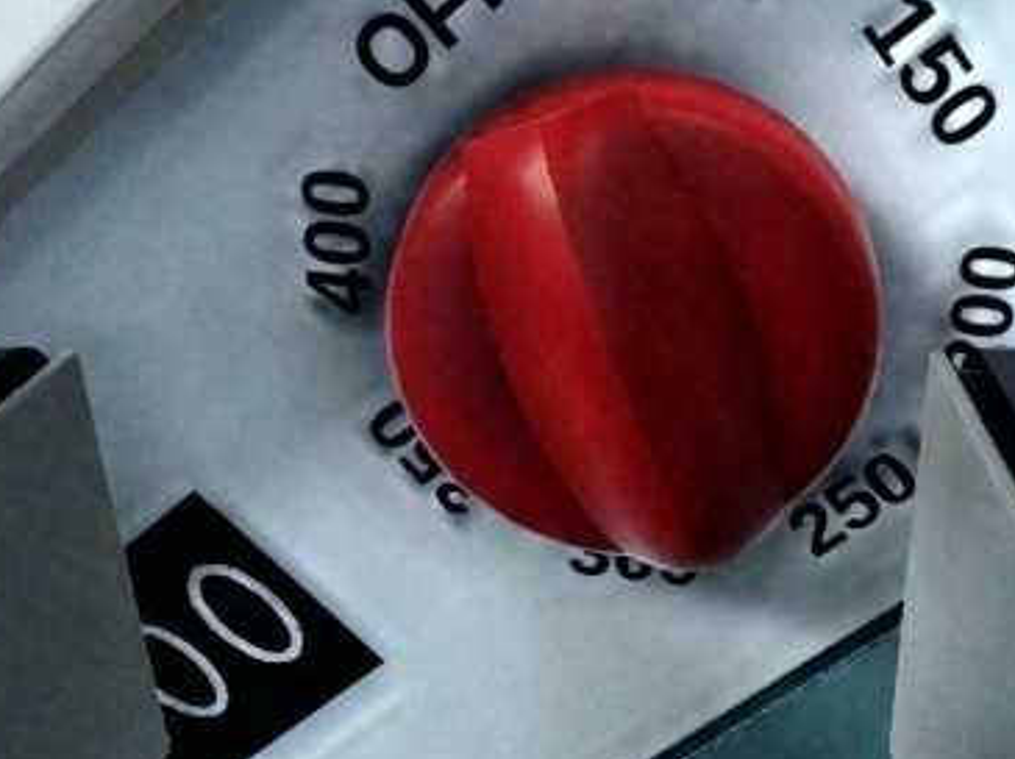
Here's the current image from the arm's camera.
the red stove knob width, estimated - 1.5 inches
